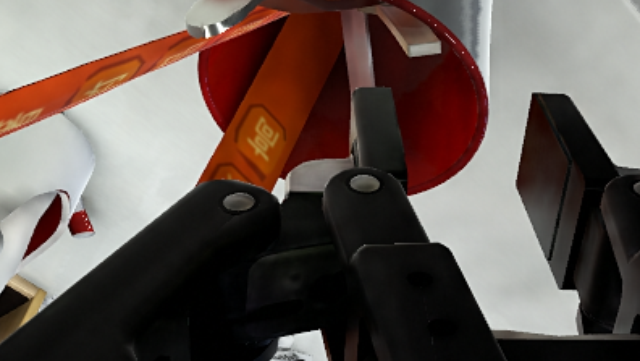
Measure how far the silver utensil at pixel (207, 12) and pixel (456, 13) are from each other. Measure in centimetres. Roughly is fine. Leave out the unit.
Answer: 7
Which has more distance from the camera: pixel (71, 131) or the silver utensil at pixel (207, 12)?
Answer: pixel (71, 131)
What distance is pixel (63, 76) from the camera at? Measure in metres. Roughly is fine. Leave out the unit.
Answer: 0.19
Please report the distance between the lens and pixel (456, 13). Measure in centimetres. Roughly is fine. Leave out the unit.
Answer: 24
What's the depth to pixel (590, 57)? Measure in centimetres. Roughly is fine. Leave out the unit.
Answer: 37
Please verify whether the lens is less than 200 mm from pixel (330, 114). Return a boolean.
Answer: False
